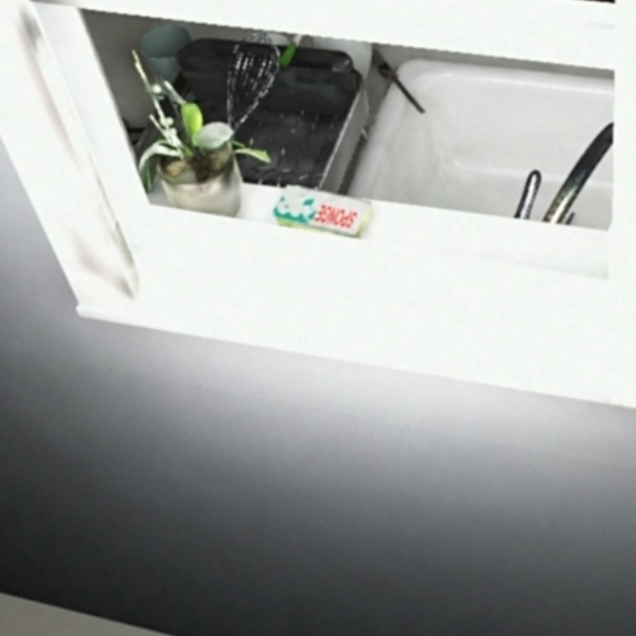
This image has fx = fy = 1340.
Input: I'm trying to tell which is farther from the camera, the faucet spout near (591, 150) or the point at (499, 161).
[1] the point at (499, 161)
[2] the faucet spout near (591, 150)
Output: [1]
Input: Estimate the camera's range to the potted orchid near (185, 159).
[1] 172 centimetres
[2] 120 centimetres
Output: [1]
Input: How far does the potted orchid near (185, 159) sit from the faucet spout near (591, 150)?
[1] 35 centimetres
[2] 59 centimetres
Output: [2]
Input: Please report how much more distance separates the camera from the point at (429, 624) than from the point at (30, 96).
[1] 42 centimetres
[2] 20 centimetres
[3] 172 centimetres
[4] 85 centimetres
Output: [4]
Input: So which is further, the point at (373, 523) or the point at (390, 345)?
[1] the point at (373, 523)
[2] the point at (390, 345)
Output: [1]
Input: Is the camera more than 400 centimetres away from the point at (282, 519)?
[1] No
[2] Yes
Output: [1]
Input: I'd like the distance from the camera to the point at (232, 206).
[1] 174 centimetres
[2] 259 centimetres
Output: [1]
